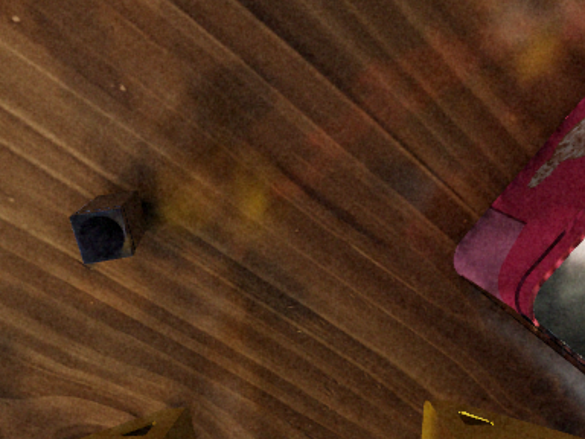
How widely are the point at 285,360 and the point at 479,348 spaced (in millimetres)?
114

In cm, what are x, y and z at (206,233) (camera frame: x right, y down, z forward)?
(-3.9, 0.8, 19.4)

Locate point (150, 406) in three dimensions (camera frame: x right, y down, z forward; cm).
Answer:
(-7.2, 9.5, 20.8)

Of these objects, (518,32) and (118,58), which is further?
(518,32)

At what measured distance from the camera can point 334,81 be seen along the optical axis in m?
0.189

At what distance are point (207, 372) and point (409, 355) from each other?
11.0 centimetres

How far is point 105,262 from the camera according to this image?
0.619 ft

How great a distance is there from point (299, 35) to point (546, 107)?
0.125 m

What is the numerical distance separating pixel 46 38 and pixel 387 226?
6.31 inches

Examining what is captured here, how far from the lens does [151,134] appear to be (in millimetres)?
181

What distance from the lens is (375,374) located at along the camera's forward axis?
229mm

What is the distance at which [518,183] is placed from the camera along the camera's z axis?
21.1cm

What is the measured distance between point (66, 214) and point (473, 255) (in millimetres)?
186

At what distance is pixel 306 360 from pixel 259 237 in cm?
7.3

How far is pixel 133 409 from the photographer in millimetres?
207

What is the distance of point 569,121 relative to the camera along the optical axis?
0.690 ft

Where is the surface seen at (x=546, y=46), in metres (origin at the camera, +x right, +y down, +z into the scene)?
(0.118, -0.079, 0.203)

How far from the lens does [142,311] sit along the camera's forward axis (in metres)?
0.197

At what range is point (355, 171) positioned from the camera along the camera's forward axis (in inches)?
7.87

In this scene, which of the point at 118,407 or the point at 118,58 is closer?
the point at 118,58

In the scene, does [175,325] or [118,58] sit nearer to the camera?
[118,58]
